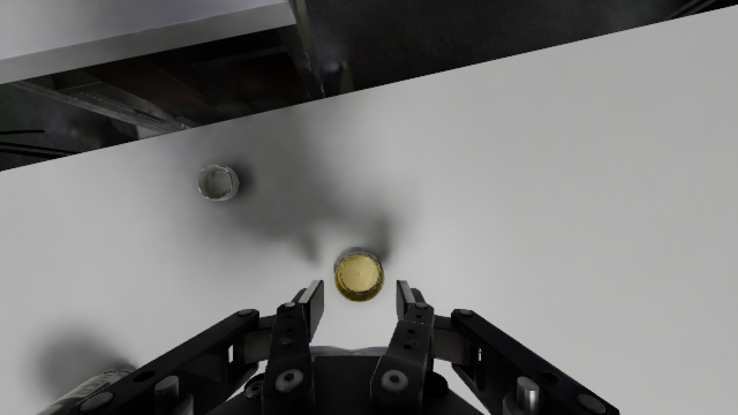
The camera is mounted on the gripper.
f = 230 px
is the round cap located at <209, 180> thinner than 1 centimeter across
No

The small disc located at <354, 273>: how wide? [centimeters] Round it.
Somewhere near 4 centimeters.

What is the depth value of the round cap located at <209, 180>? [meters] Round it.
I'd estimate 0.19 meters.

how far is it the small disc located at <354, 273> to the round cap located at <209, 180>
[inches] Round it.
About 6 inches, straight-line.

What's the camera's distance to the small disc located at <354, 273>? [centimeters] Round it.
Close to 20 centimeters.

